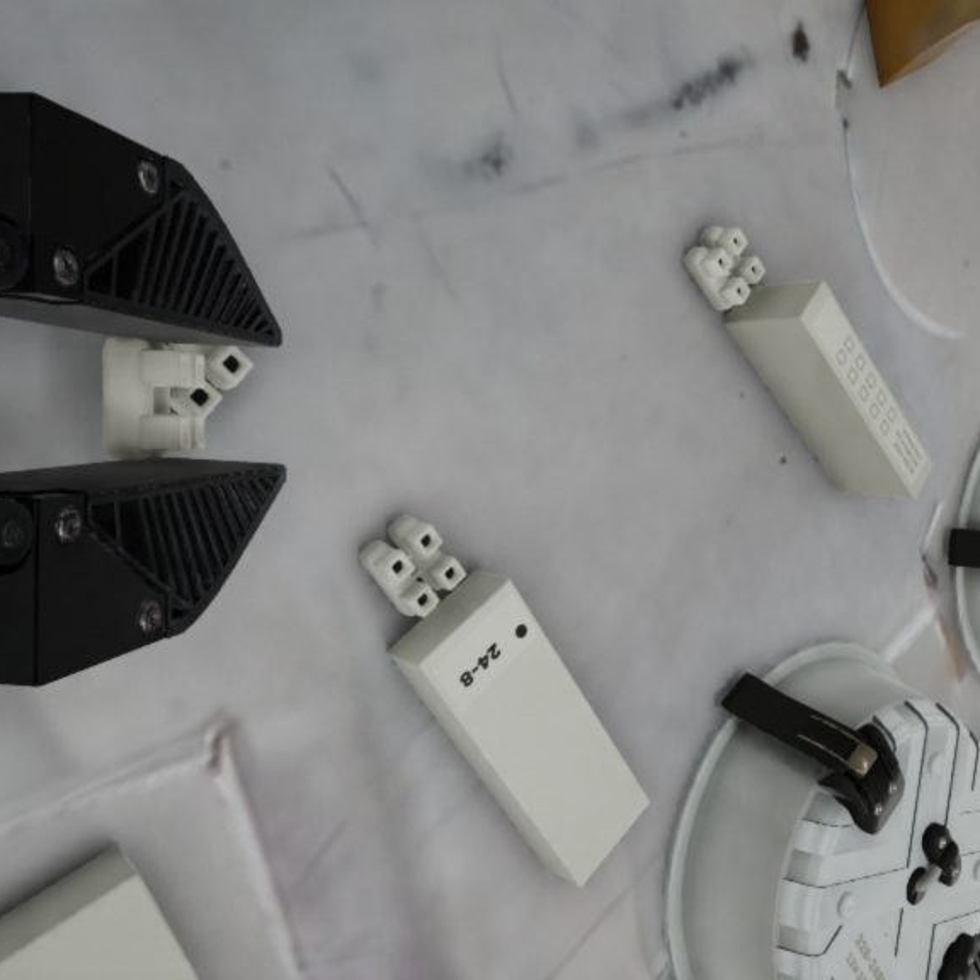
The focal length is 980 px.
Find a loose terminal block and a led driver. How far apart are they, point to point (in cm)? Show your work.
Loose terminal block: pixel (727, 271), depth ≈ 32.2 cm
Led driver: pixel (502, 649), depth ≈ 27.0 cm
Gap in the image plane ≈ 13.4 cm
Depth gap = 32.2 − 27.0 = 5.2 cm
Straight-line distance = √(gap in the image plane² + depth gap²) = √(13.4² + 5.2²) = 14.4 cm
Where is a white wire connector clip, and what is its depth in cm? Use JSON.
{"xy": [143, 421], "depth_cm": 18.0}
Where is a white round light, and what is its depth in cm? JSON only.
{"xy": [788, 805], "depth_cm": 33.4}
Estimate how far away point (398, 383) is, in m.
0.26
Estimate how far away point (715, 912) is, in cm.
34.0
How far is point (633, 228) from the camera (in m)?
0.31
